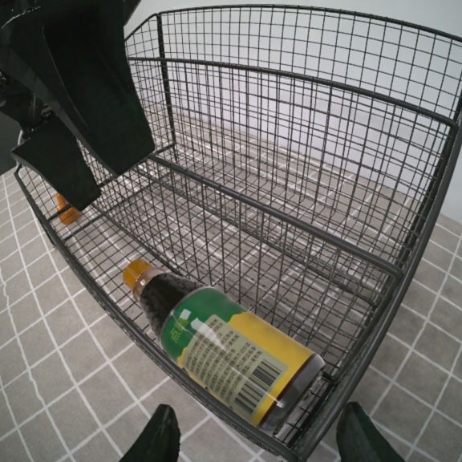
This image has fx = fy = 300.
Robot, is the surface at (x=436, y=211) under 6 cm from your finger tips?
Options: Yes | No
No
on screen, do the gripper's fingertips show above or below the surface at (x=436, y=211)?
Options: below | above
below
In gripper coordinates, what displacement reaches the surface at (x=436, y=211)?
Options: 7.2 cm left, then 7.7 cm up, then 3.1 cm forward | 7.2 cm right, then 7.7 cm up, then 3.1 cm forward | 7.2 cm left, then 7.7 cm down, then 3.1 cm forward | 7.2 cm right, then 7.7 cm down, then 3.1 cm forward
7.2 cm right, then 7.7 cm up, then 3.1 cm forward
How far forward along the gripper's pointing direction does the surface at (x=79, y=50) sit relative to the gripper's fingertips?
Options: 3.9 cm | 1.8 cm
3.9 cm
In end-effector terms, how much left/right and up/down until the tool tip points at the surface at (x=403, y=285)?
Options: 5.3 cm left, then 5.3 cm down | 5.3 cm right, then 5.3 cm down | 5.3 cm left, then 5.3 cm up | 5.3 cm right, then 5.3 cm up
5.3 cm right, then 5.3 cm up
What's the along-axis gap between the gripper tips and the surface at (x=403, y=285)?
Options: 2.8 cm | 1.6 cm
1.6 cm
